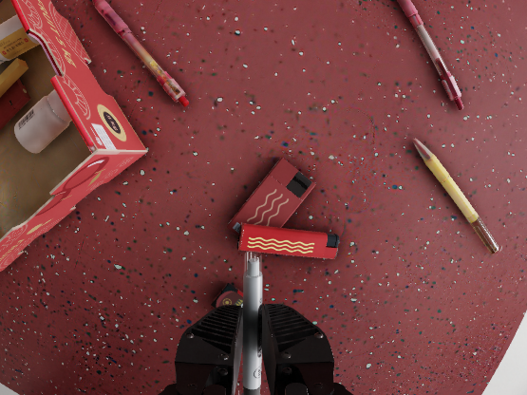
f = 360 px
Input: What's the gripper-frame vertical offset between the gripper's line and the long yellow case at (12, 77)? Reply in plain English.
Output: Seen from the wrist camera, the long yellow case sits off the gripper axis vertically, at 0.159 m up.
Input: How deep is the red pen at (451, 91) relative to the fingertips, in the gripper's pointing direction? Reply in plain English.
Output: In the pointing direction, the distance still to close between the jaws and the red pen at (451, 91) is 0.092 m.
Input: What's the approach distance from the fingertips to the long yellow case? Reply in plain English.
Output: Moving straight along its axis, the tool tip reaches the level of the long yellow case after 0.099 m.
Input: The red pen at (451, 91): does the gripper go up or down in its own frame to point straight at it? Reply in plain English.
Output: For pointing at the red pen at (451, 91), the required vertical shift in the gripper's own frame is up.
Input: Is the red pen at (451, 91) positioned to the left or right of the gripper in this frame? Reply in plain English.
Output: From the hand's current position, the red pen at (451, 91) is to the right.
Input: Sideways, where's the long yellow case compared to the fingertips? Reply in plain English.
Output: The lateral offset of the long yellow case from the gripper fingertips is 0.215 m left.
